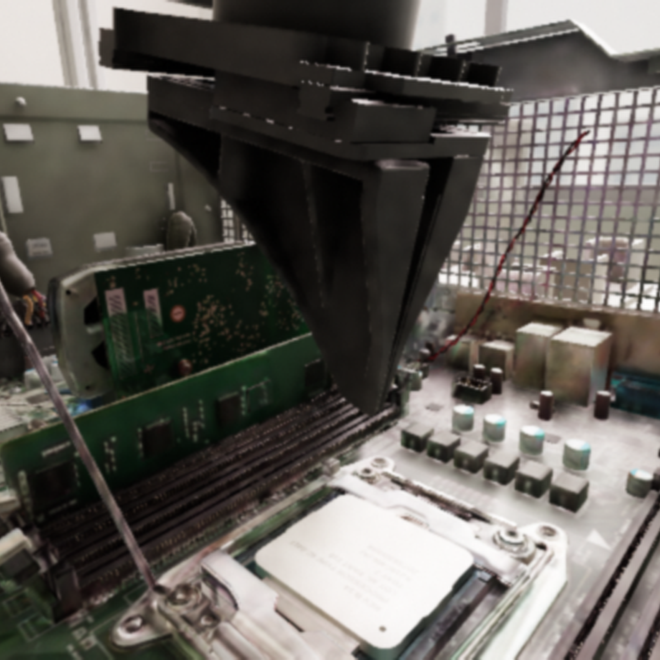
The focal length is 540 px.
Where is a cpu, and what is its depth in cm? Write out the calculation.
Pixel: (344, 566)
Edge pixels: (301, 519), (428, 632)
Apparent size = sqrt((428 - 301)^2 + (632 - 519)^2) = 170 px
Real size ≈ 4.3 cm
Depth = focal length * real size / apparent size = 540 * 4.3 / 170 = 13.7 cm
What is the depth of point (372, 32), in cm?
13.2
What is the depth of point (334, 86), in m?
0.11
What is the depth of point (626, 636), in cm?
11.8
